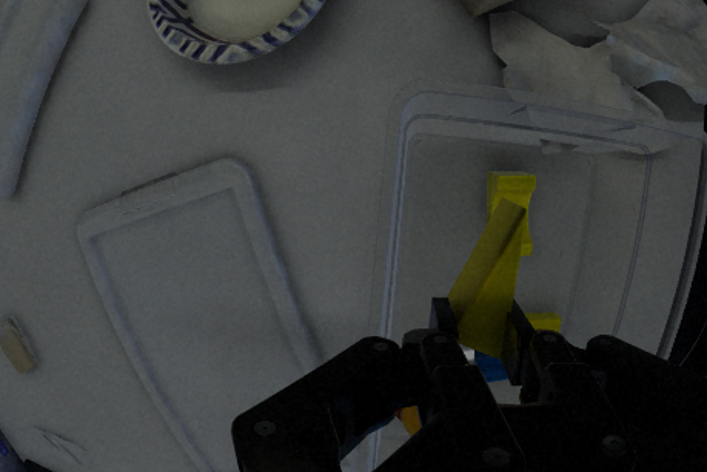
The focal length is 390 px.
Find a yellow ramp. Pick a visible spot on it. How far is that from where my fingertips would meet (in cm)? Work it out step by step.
Where the fingertips would meet: at (471, 318), depth ~ 16.2 cm
Yellow ramp: at (476, 313), depth ~ 14.3 cm
Forward = object depth - fingertip depth = 14.3 - 16.2 = -1.9 cm
Right of the fingertips ~ -0.2 cm
Down from the fingertips ~ -0.8 cm
Straight-line distance = sqrt(forward**2 + right**2 + down**2) = sqrt((-1.9)**2 + (-0.2)**2 + (-0.8)**2) = 2.1 cm
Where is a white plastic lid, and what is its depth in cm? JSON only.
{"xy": [182, 292], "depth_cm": 30.0}
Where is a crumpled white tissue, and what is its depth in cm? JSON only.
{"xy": [673, 40], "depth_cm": 26.0}
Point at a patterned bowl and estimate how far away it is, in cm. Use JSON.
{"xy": [270, 5], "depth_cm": 27.0}
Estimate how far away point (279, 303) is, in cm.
29.8
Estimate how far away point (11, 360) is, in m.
0.302
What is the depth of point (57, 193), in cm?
28.6
